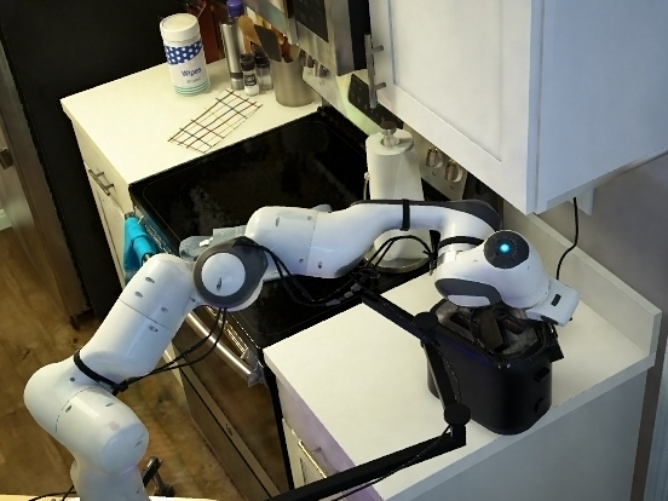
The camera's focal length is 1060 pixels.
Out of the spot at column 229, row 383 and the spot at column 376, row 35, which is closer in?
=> The spot at column 376, row 35.
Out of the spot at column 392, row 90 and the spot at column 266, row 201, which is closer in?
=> The spot at column 392, row 90.
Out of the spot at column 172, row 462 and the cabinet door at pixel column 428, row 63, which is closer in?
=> The cabinet door at pixel column 428, row 63.
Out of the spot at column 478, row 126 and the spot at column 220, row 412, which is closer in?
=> The spot at column 478, row 126.
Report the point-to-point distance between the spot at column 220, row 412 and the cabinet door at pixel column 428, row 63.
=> 1.39 m.
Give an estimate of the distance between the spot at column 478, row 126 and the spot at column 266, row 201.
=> 0.99 m.
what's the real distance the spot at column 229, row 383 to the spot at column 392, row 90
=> 1.00 m.
